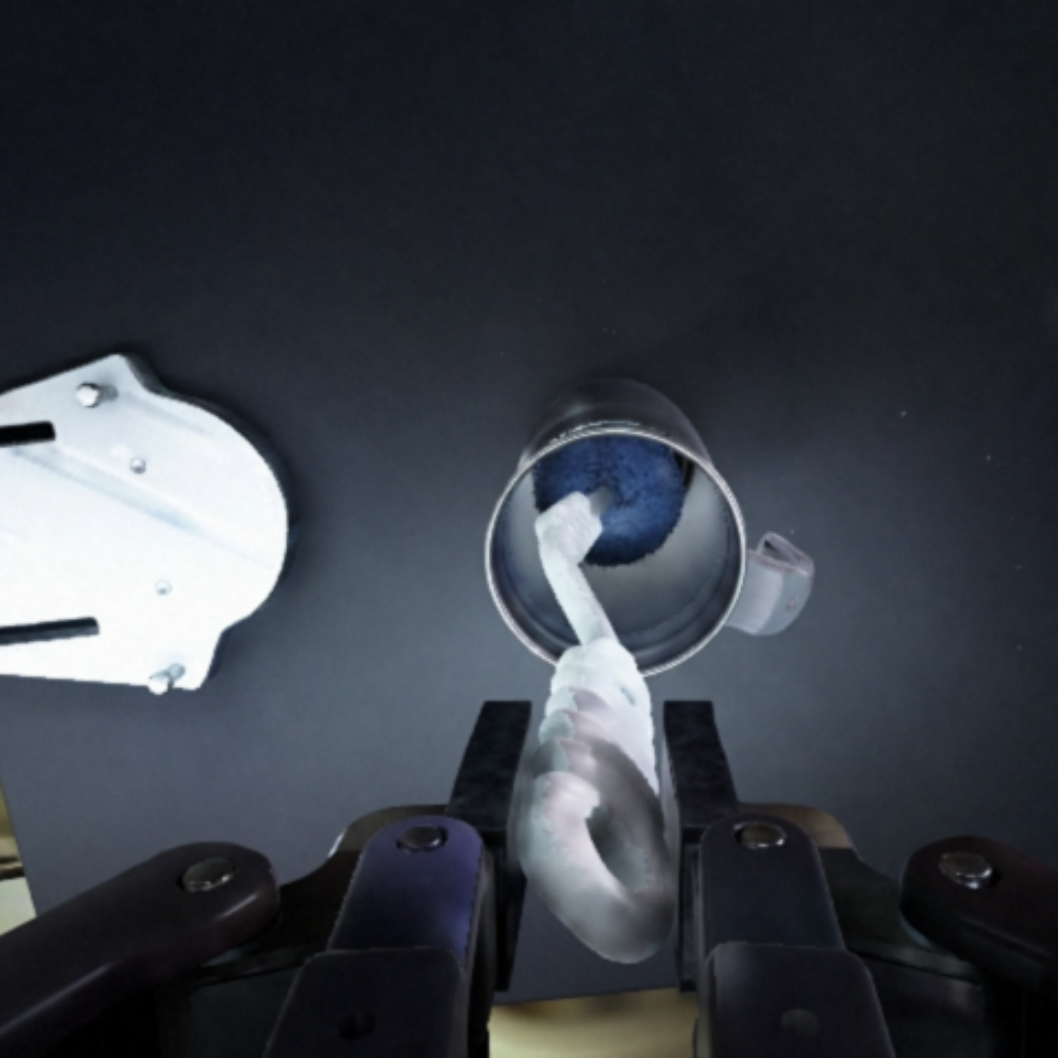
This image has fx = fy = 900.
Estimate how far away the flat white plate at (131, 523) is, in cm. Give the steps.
Real size ≈ 18.3 cm
Edge pixels: (103, 357), (103, 683)
Apparent size = 683 - 357 = 326 px
Distance = focal length · real size / apparent size = 900 · 18.3 / 326 = 50.5 cm
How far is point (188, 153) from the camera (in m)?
0.48
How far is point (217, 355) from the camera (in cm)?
49.7
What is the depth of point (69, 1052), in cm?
7.7
